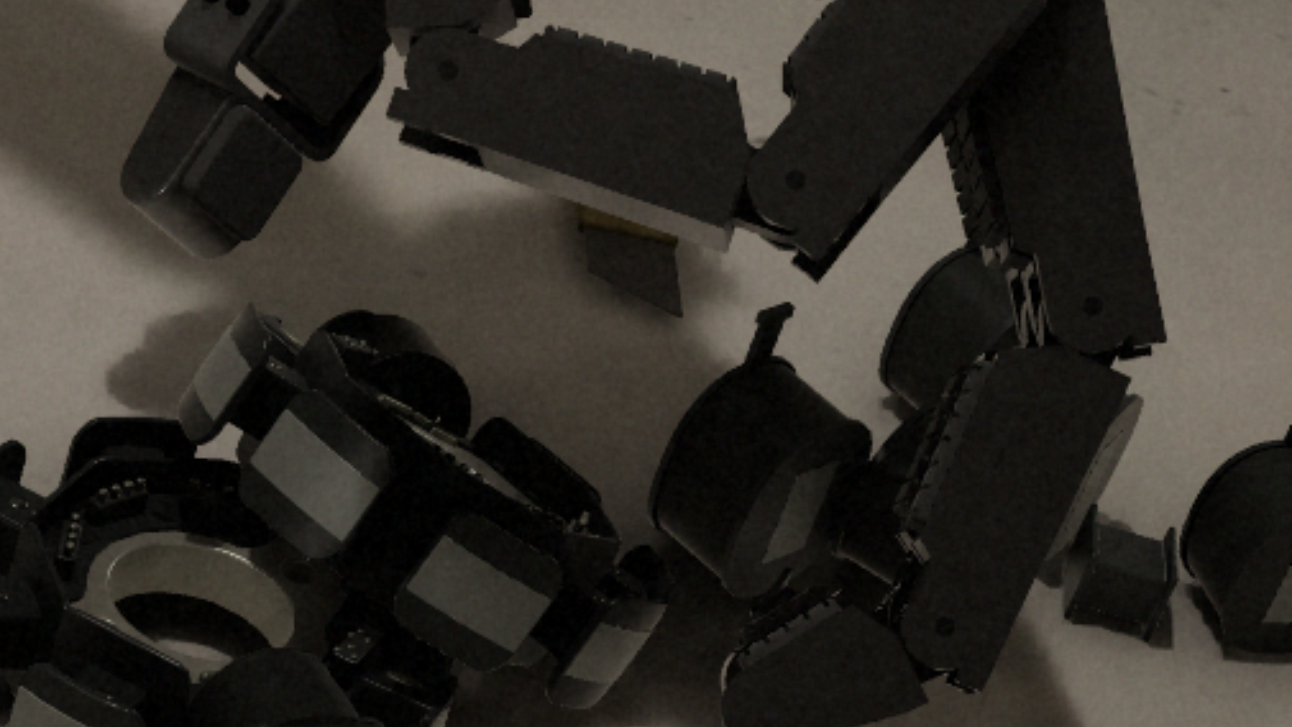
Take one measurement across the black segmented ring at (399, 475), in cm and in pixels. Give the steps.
Real size ≈ 8.2 cm
Opposite edges: (230, 325), (621, 672)
Apparent size = sqrt((621 - 230)^2 + (672 - 325)^2) = 523 px
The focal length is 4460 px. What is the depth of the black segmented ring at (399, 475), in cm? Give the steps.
Distance = focal length * real size / apparent size = 4460 * 8.2 / 523 = 69.9 cm
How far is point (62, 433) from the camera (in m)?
0.76
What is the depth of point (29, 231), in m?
0.80
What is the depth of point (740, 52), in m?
0.92
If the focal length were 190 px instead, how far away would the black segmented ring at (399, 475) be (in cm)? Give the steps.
Distance = focal length * real size / apparent size = 190 * 8.2 / 523 = 3.0 cm
